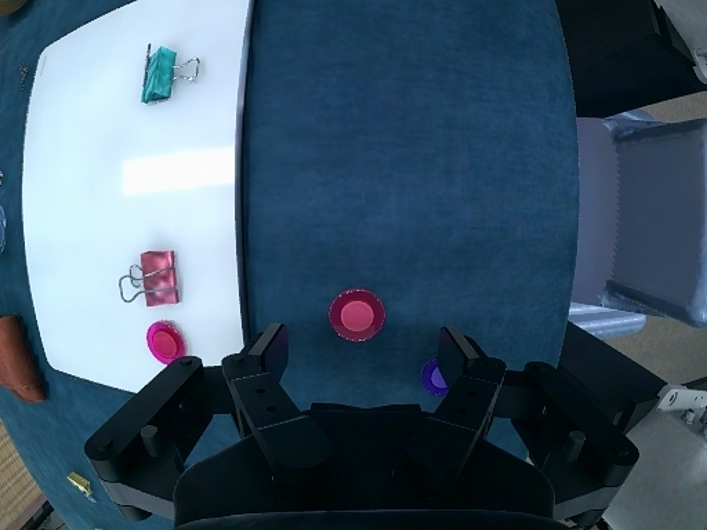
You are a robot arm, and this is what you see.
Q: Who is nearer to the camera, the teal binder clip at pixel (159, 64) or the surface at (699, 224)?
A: The teal binder clip at pixel (159, 64)
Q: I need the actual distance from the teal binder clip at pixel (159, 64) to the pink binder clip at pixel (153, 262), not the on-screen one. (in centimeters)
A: 11.8 cm
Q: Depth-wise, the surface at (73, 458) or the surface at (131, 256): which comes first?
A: The surface at (131, 256)
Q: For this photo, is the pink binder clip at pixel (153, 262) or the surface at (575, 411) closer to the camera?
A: The surface at (575, 411)
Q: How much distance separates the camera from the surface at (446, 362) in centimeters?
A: 13.2 cm
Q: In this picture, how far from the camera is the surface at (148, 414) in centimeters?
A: 6.6 cm
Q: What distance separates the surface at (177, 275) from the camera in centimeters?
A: 16.9 cm
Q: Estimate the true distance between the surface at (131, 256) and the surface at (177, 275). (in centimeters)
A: 3.8 cm
